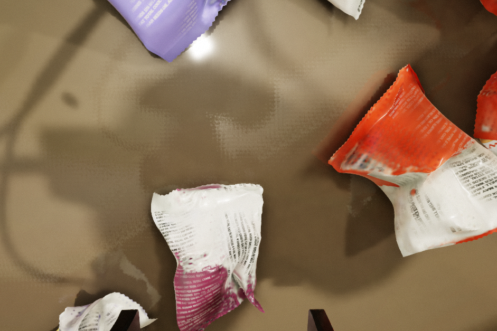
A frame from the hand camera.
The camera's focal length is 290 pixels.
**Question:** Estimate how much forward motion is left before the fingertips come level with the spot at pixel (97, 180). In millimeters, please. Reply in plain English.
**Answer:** To be level with the spot at pixel (97, 180), the gripper must still advance 65 millimeters.

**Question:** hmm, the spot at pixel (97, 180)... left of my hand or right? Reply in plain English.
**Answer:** To bring the tool in line with the spot at pixel (97, 180), nudge it left.

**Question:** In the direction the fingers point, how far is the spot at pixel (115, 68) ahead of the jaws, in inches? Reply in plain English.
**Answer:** The forward offset of the spot at pixel (115, 68) from the gripper's fingertips along the approach axis is 2.4 inches.

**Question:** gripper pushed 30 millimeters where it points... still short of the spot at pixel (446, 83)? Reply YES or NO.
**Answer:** YES

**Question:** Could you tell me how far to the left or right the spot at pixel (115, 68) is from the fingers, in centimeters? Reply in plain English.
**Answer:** For the fingers to line up with the spot at pixel (115, 68), the hand should shift 6.4 centimeters to the left.

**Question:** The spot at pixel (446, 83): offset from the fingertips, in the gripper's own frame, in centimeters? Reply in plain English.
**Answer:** Using the gripper's own axes, the move from the fingertips to the spot at pixel (446, 83) is 14.6 centimeters to the right, 11.6 centimeters up and 8.1 centimeters forward.

